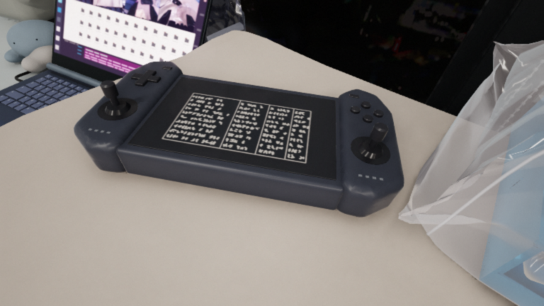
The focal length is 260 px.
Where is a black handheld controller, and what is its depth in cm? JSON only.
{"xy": [159, 120], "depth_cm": 17.4}
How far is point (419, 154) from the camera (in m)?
0.20
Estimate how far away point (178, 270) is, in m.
0.13
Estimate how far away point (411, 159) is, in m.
0.20
